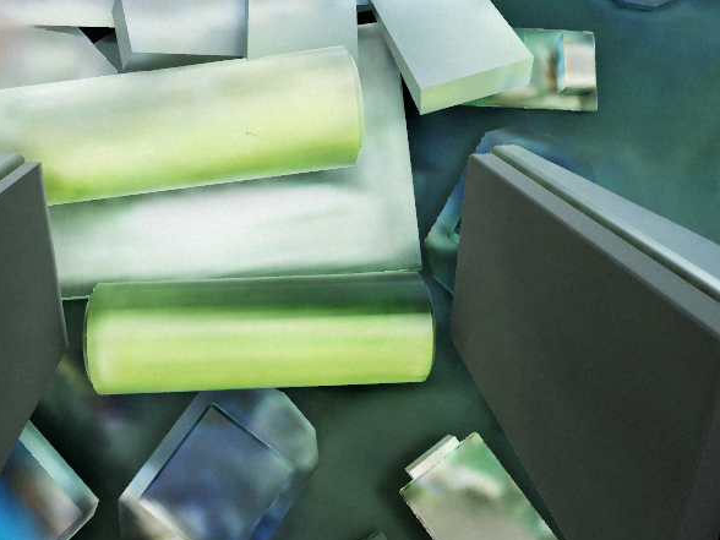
Prompt: distance gripper fingertips→the spot at column 274, row 16 (centimeters)?
Response: 3.6 cm.

Prompt: On which side, left or right, of the fingers is the spot at column 163, row 216?
Response: Left.

Prompt: how far till the fingertips are even with the spot at column 163, row 216
(Unit: centimeters)
Response: 1.4 cm.

